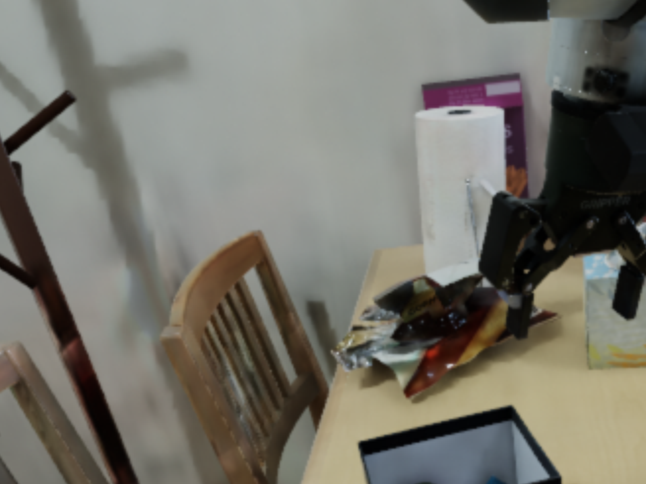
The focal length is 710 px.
Point [572, 457] lies at roughly 71 cm from the camera.
By my estimate, point [446, 148] is 111 cm from the camera.
In this image, the depth of point [371, 174] is roughly 149 cm.
Between point [359, 187] and point [444, 207], the lens is nearest to point [444, 207].
Point [4, 109] is at a depth of 159 cm.
From the viewpoint of this photo, point [534, 392] is 85 cm away.
The distance of point [444, 207] from point [4, 109] is about 94 cm.
